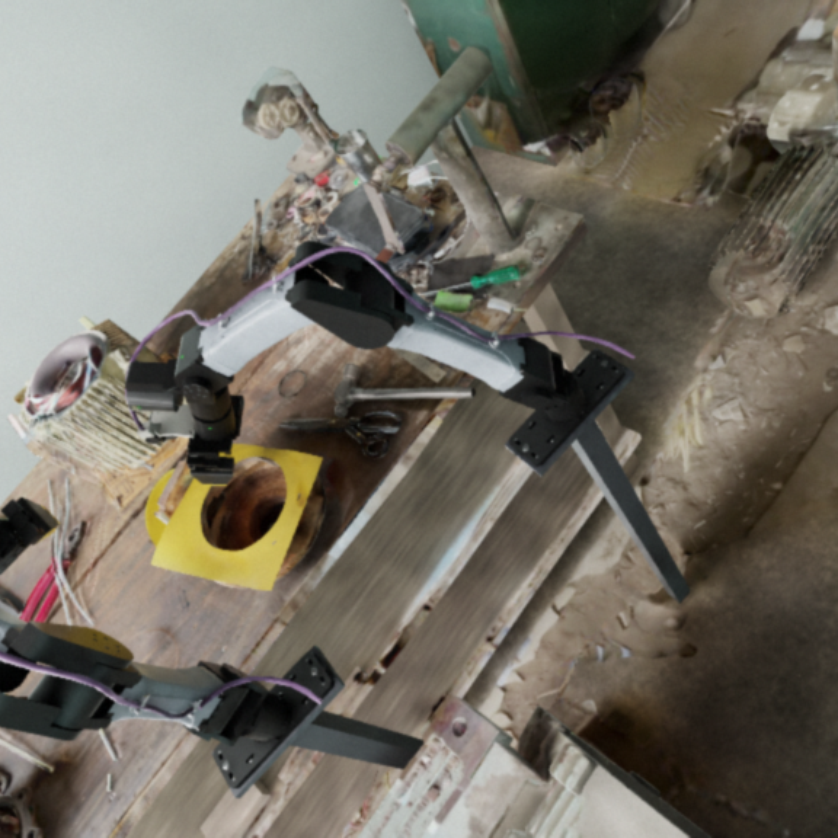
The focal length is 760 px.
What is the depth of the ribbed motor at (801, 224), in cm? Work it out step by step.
Real size ≈ 25.7 cm
Edge pixels: (754, 193), (830, 244)
Size in the image = √((830 − 754)² + (244 − 193)²) = 92 px
Distance = focal length × real size ÷ size in the image = 760 × 25.7 ÷ 92 = 212.3 cm
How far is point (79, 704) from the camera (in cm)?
74.6
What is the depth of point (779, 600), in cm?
184.3
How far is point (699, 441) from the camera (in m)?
2.120
